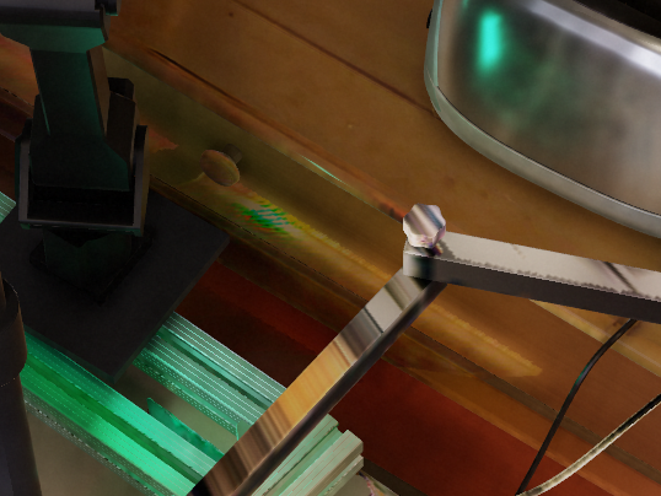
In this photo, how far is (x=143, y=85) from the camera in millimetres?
2817

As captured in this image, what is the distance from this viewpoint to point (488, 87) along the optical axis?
8.433ft

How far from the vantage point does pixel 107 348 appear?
2658mm

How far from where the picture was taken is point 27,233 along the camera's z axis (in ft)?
8.881

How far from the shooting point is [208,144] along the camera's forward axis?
111.24 inches

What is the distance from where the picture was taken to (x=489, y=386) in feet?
9.341

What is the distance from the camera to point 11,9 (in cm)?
234.4

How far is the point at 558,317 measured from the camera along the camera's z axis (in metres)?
2.700

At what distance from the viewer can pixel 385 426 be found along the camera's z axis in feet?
9.879
